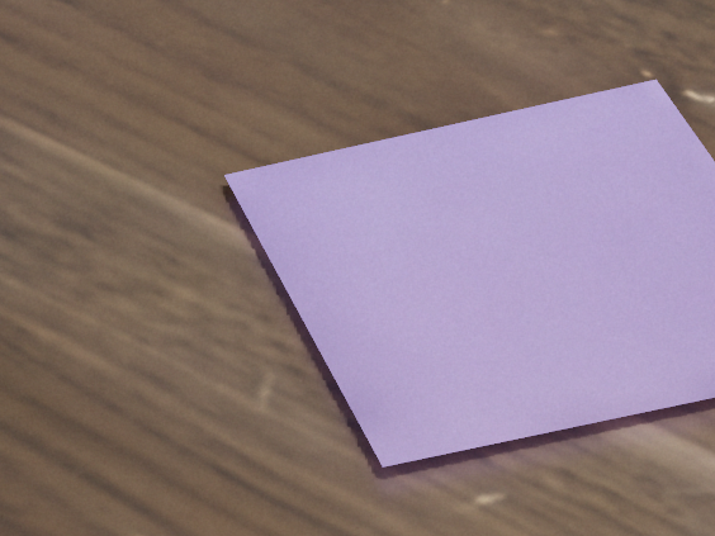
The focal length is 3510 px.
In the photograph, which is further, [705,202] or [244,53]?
[244,53]

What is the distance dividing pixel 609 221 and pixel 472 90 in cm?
4.5

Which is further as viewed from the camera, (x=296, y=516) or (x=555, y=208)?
(x=555, y=208)

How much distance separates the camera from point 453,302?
0.531 metres

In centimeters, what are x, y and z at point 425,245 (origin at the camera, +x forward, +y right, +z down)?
(54.3, 1.0, -0.4)

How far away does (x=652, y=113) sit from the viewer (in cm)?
56.9

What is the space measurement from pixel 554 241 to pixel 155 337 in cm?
6.4

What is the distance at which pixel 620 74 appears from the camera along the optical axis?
583 mm

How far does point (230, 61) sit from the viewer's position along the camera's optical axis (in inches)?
23.16

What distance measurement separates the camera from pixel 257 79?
58.4 cm

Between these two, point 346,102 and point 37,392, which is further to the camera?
point 346,102

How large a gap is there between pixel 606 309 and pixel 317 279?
0.146 ft

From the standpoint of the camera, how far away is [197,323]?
1.748 feet

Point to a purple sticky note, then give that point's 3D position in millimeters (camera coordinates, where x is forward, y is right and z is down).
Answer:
[460, 281], at (535, 16, 2)

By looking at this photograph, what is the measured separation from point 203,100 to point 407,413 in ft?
0.296

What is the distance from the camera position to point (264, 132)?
0.572m

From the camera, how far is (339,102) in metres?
0.578

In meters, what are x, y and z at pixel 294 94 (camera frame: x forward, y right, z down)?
(0.580, -0.010, -0.029)
